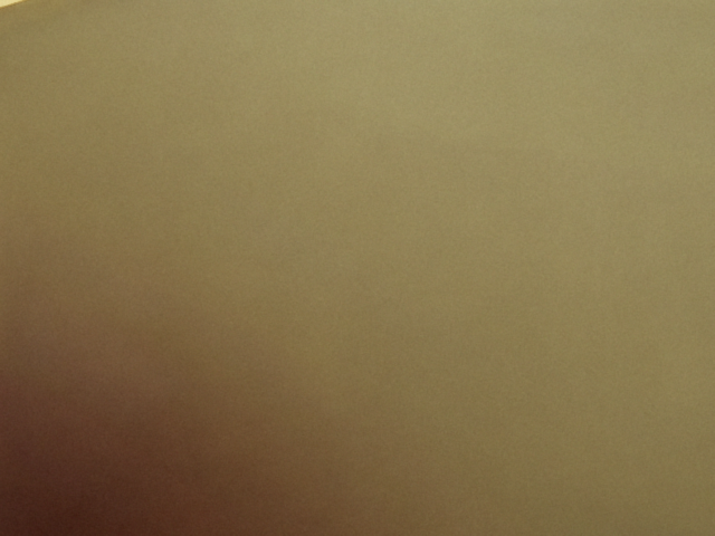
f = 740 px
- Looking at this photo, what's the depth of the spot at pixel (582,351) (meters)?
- Somewhere near 0.095m.
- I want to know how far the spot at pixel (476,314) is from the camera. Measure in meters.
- About 0.095m from the camera.
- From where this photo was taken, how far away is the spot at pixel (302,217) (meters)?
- The depth is 0.095m.
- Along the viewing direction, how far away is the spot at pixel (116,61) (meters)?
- 0.095m or so.
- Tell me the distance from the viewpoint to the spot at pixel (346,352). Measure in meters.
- 0.095m from the camera.
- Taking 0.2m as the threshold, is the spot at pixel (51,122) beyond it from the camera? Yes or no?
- No
